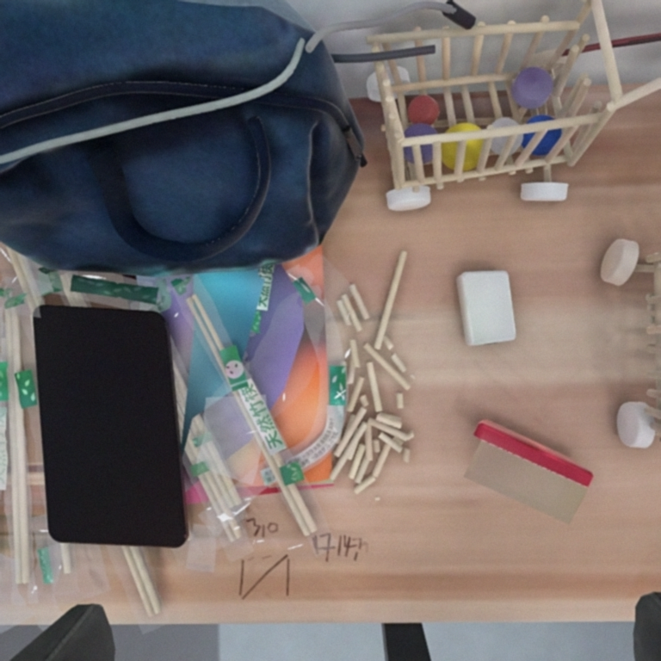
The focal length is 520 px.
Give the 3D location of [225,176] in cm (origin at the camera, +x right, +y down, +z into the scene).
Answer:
(-5.8, -8.5, 28.9)

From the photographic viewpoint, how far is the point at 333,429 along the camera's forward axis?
1.243ft

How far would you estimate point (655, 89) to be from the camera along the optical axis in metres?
0.25

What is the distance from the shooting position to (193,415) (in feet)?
1.25

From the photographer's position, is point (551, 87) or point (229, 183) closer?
point (229, 183)

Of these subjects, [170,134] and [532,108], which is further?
[532,108]

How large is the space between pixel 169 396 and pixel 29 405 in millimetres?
109

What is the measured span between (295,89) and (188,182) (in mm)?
83

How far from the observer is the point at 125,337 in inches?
14.95

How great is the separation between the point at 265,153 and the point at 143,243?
12.1 cm

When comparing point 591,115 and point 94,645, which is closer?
point 94,645

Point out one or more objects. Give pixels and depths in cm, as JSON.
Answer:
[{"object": "red-topped block", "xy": [549, 491], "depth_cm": 35.2}, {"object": "wrapped chopsticks", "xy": [143, 603], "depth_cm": 38.1}, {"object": "black phone", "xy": [98, 441], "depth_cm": 37.8}]

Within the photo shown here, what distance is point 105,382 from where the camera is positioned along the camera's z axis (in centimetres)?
37.9

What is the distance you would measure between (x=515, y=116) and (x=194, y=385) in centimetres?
29.3

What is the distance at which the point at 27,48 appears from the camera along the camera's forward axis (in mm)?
237

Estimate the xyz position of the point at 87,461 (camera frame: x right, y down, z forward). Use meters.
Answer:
(-0.175, 0.095, 0.378)

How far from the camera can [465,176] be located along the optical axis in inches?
13.82

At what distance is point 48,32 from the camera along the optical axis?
0.771ft
